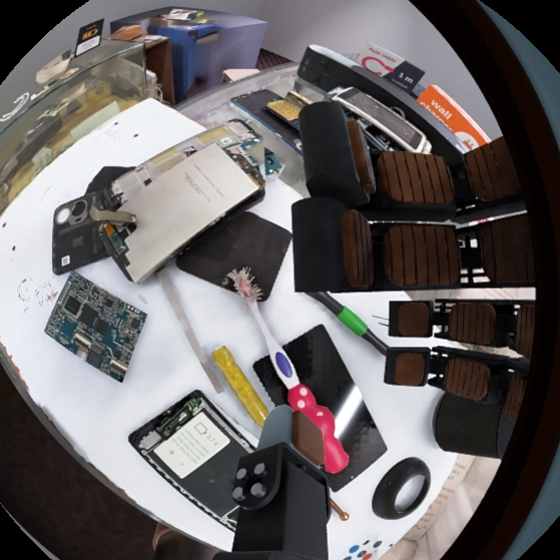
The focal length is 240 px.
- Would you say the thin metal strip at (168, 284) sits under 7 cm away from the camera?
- no
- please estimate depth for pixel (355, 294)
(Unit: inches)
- 9.0 in.
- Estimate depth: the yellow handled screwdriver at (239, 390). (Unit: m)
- It's about 0.161 m away.
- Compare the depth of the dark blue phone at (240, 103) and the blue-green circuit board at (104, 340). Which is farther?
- The dark blue phone is more distant.
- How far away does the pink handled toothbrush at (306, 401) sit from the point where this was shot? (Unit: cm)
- 16.6 cm, roughly.
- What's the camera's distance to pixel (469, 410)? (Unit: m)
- Pixel (469, 410) sits about 0.160 m away.
